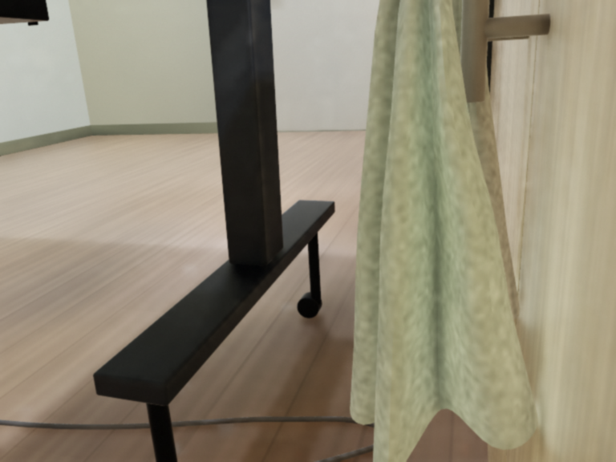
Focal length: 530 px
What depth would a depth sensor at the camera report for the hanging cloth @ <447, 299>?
233 mm

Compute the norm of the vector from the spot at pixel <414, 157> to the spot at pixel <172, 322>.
454 mm

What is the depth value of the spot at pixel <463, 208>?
207 mm

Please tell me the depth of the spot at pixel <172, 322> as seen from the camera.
605 mm

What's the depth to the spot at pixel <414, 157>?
219 mm

